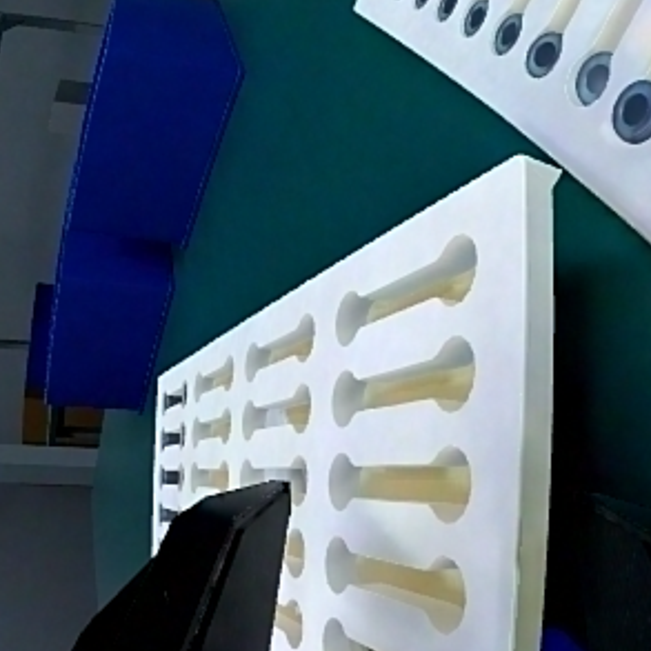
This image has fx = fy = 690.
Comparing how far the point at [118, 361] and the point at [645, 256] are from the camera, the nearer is the point at [645, 256].
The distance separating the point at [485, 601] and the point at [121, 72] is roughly 33.4 centimetres.
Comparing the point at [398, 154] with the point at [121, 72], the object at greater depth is the point at [121, 72].
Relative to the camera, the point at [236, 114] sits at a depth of 35.9 centimetres.
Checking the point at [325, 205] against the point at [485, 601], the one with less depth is the point at [485, 601].
